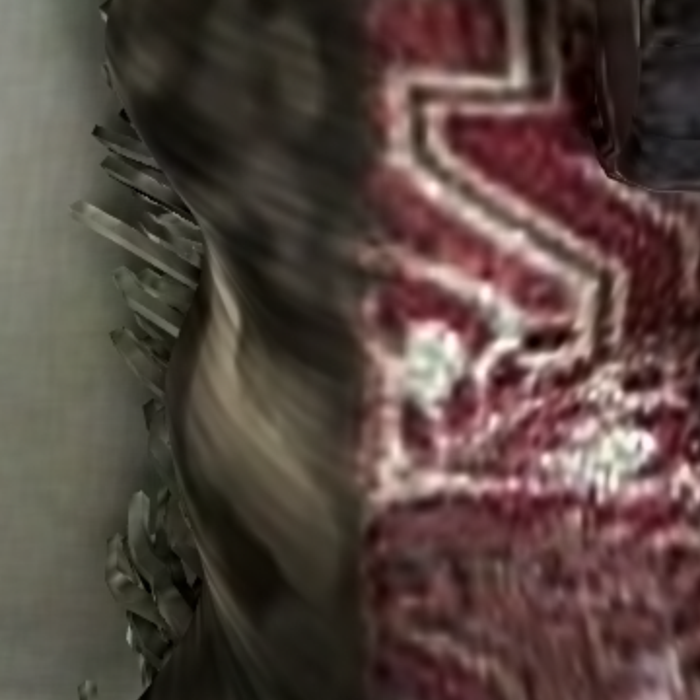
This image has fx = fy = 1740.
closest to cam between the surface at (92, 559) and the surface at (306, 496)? surface at (306, 496)
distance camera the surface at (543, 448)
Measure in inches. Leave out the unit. 11.2
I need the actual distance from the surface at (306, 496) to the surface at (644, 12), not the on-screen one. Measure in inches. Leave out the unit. 4.6
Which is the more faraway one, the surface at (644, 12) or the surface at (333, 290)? surface at (333, 290)
